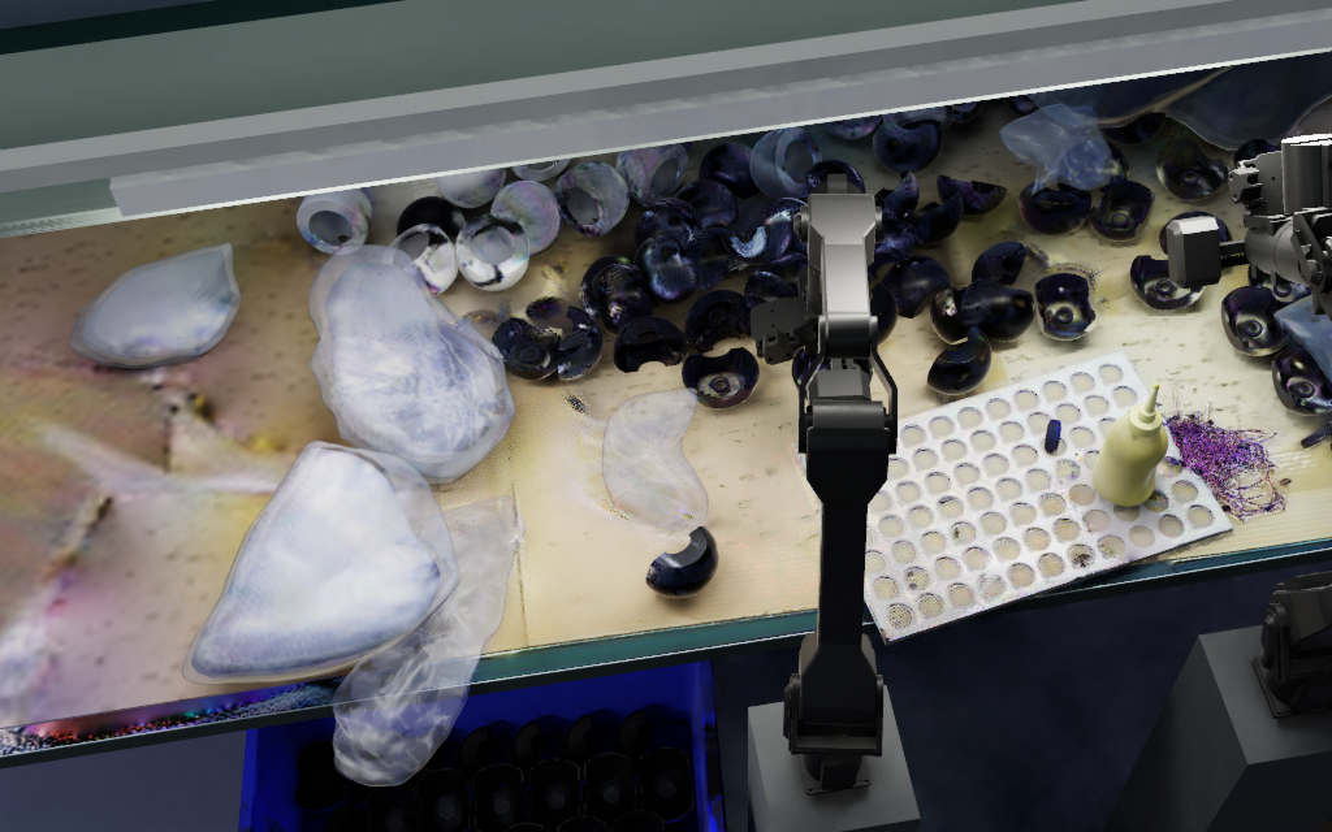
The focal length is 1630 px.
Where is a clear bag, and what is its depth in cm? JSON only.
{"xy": [370, 746], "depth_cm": 156.8}
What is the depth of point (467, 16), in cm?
155.1
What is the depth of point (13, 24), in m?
2.23
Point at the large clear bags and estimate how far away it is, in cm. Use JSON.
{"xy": [319, 586], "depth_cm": 159.6}
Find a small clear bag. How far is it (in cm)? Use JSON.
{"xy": [645, 450], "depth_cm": 173.5}
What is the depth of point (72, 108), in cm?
150.1
